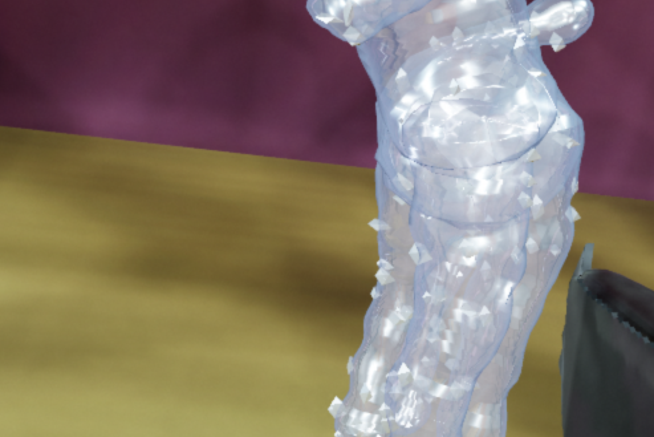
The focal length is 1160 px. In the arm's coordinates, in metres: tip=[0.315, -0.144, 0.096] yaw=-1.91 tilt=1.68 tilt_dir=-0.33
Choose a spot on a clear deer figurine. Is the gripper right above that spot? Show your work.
Clear deer figurine: at (460, 231)
Where the gripper would land: below the picture
Gap right in the picture ≈ 0.032 m
Gap up in the picture ≈ 0.037 m
Picture right, in the arm's axes = (cos(yaw), sin(yaw)) = (cos(-1.91), sin(-1.91)) = (-0.333, -0.943)
Picture up, in the arm's axes = (-sin(yaw), cos(yaw)) = (0.943, -0.333)
Move = gap right × picture right + gap up × picture up = 0.032 × (-0.333, -0.943) + 0.037 × (0.943, -0.333) = (0.024, -0.042) m
Target = tip + move = (0.315, -0.144) + (0.024, -0.042) = (0.339, -0.186) m
Distance to move = √(0.024² + (-0.042)²) = 0.048 m
Lined up (within 0.02 m)? 0.048 ≥ 0.02, so no
